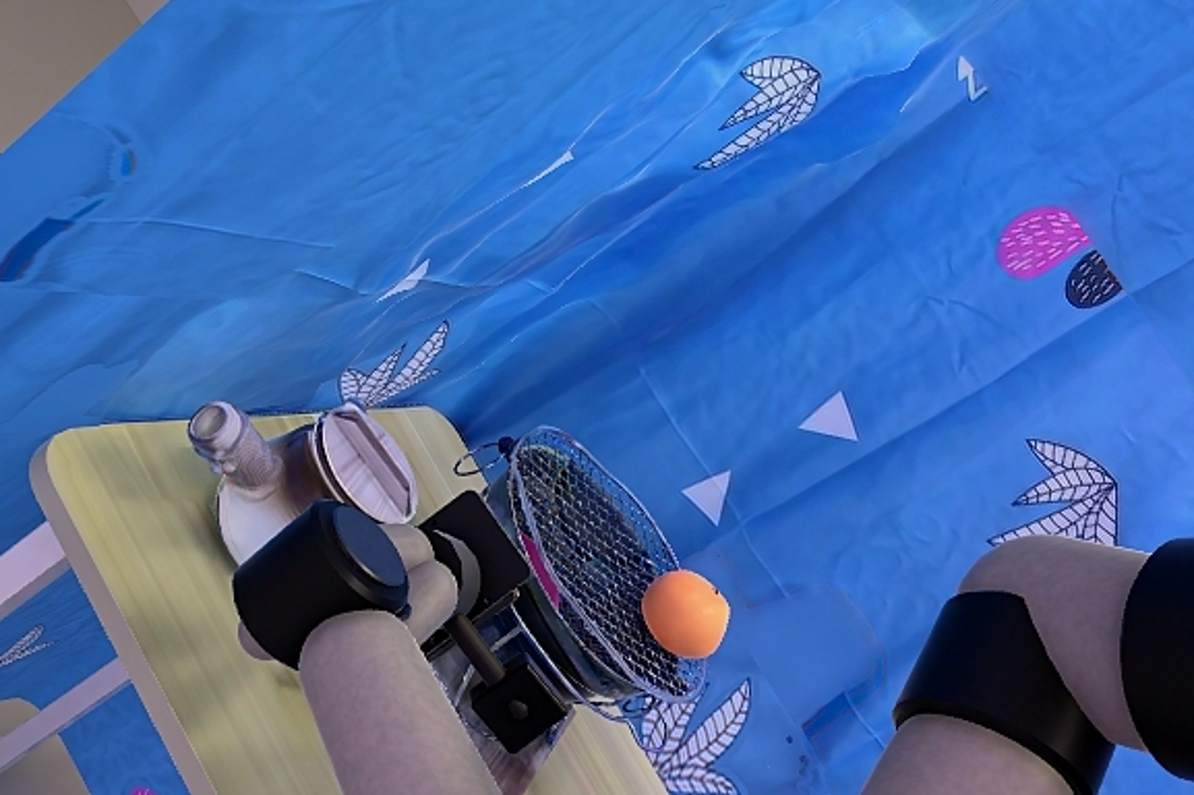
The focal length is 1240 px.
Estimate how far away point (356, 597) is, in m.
0.549
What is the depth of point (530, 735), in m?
0.708
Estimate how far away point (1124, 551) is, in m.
0.519
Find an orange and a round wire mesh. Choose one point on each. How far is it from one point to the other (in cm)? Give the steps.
Orange: pixel (694, 601), depth ~ 99.1 cm
Round wire mesh: pixel (690, 698), depth ~ 100.0 cm
Offset across the image ~ 8.0 cm
Depth offset = 100.0 - 99.1 = 0.9 cm
Straight-line distance = sqrt(offset across the image**2 + depth offset**2) = sqrt(8.0**2 + 0.9**2) = 8.1 cm
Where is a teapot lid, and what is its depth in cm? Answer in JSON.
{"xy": [373, 460], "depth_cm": 89.5}
